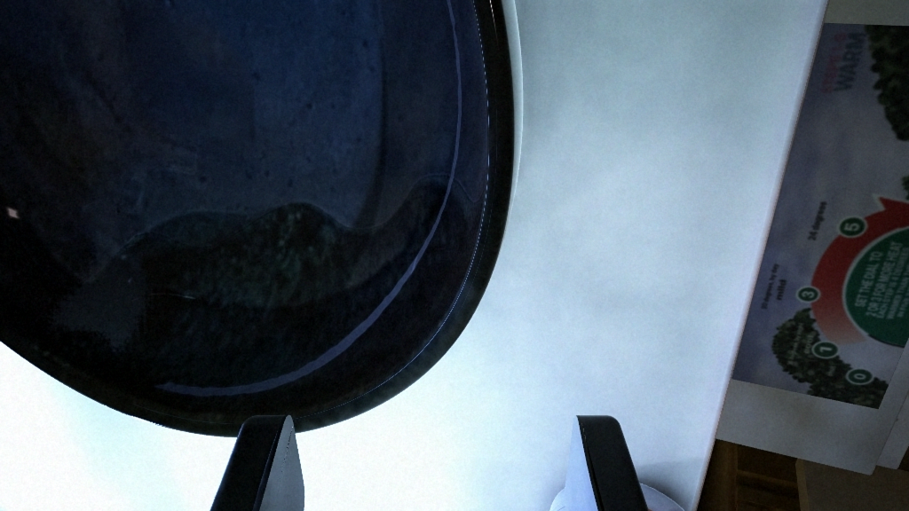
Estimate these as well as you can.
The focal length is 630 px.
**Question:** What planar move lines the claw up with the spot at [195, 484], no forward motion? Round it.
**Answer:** You'd go 0.13 meters left and 0.18 meters down.

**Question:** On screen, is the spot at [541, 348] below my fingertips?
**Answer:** No.

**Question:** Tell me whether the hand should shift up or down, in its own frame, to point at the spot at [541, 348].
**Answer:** Shift down.

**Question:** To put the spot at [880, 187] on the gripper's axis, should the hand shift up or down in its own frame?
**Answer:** Move down.

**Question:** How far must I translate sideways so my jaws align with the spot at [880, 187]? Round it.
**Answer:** Approximately 0.20 meters right.

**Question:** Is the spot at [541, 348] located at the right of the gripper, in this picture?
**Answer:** yes

